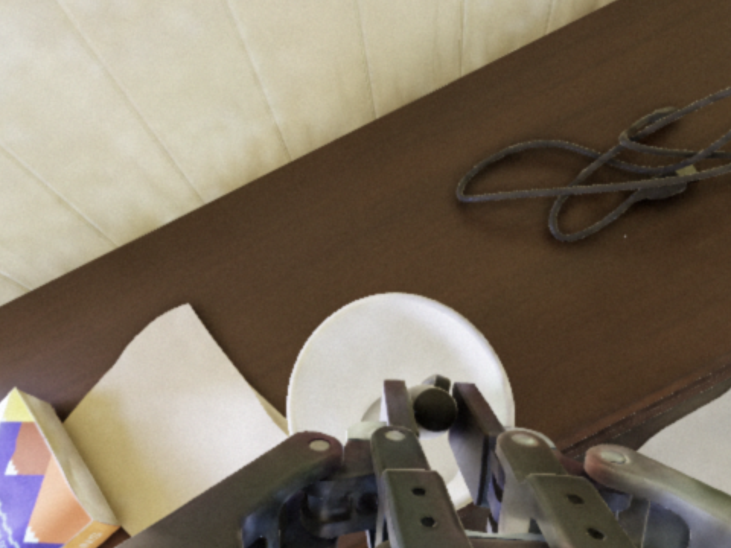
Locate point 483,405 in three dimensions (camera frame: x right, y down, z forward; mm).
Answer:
(34, 38, 147)

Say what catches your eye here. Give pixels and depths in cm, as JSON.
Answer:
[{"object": "black cable", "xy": [660, 183], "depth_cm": 31.6}]

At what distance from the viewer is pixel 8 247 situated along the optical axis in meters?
0.37

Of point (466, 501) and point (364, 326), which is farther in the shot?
point (364, 326)

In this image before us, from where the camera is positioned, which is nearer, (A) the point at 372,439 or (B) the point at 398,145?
(A) the point at 372,439

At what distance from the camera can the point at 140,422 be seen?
0.32 meters

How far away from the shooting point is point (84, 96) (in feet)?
1.02

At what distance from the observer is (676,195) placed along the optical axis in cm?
34.9

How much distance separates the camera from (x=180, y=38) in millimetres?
314

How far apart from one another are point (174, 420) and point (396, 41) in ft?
1.04

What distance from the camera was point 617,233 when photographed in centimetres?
34.2

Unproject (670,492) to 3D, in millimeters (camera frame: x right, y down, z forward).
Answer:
(61, 44, 104)

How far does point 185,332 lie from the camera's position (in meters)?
0.34

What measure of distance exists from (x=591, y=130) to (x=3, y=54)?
0.38m

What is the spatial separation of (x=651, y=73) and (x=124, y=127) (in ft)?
1.25

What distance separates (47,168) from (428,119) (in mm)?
277

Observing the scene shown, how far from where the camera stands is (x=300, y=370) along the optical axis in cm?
21.0

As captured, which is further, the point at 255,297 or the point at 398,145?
the point at 398,145
